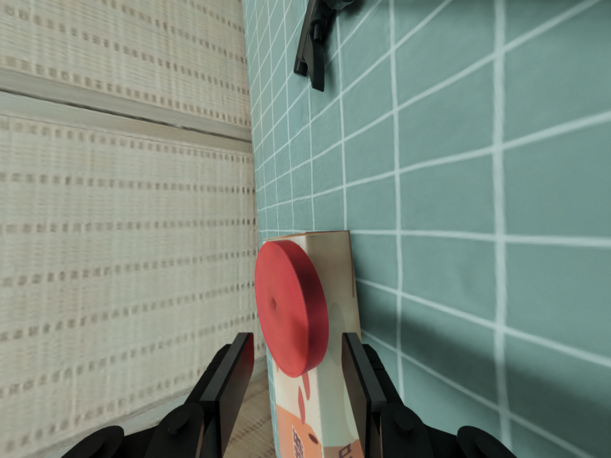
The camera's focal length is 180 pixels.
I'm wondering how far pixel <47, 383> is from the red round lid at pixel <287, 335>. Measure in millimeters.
348 millimetres.

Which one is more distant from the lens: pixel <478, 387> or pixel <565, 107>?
Pixel <478, 387>.

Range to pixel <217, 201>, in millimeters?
348 millimetres.

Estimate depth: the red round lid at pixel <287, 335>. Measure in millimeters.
124 millimetres.

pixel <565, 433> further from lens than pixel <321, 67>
No.

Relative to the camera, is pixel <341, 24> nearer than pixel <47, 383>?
Yes.

